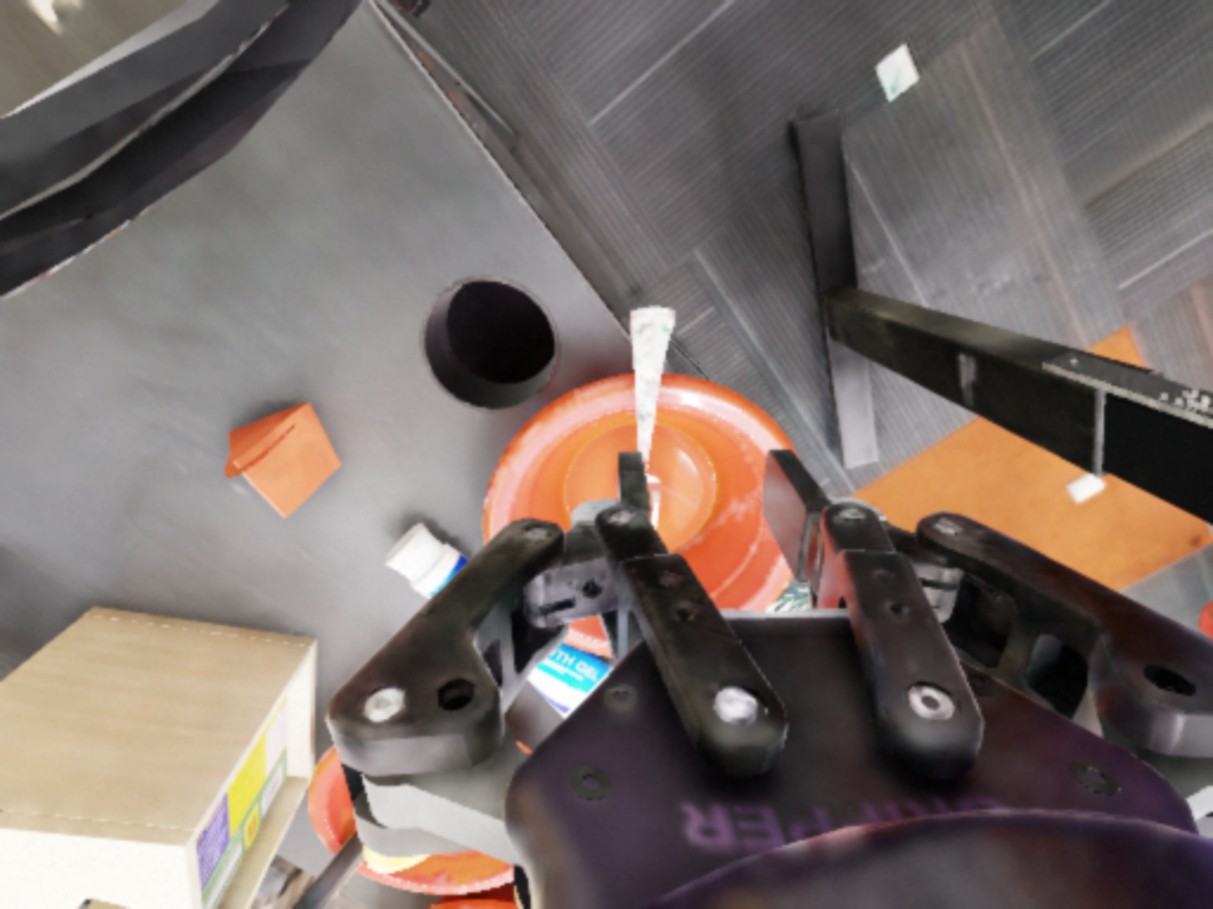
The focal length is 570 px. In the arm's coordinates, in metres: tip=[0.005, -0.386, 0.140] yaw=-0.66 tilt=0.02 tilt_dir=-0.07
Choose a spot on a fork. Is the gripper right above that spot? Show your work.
Fork: at (645, 344)
Where the gripper would land: (659, 379)
Error right in the picture: about -0.009 m
Error up in the picture: about 0.022 m
Picture right, in the arm's axes = (cos(yaw), sin(yaw)) = (cos(-0.66), sin(-0.66)) = (0.790, -0.613)
Picture up, in the arm's axes = (-sin(yaw), cos(yaw)) = (0.613, 0.790)
Move = error right * picture right + error up * picture up = -0.009 * (0.790, -0.613) + 0.022 * (0.613, 0.790) = (0.006, 0.023) m
Goal = tip + move = (0.005, -0.386) + (0.006, 0.023) = (0.011, -0.363) m
Length of the move = sqrt(0.006^2 + 0.023^2) = 0.024 m
Lined up (within 0.02 m)? 0.024 >= 0.02, so no
